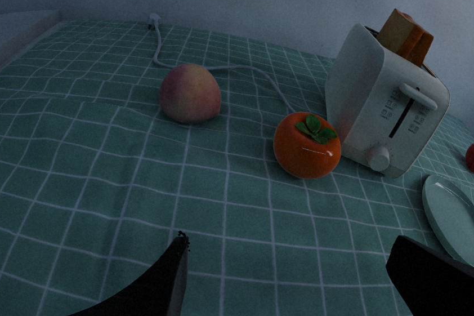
The pink peach located at (189, 82): offset from the fingertips, in the hand frame? -> left: 6.7 cm, then up: 7.2 cm, then forward: 21.6 cm
The spot at (48, 263): offset from the fingertips, in the hand frame? -> left: 17.6 cm, then down: 6.0 cm, then forward: 5.9 cm
The round plate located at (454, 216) — left of the gripper or not? -> nope
Figure out the distance from the fingertips to the orange persimmon. -> 20.0 cm
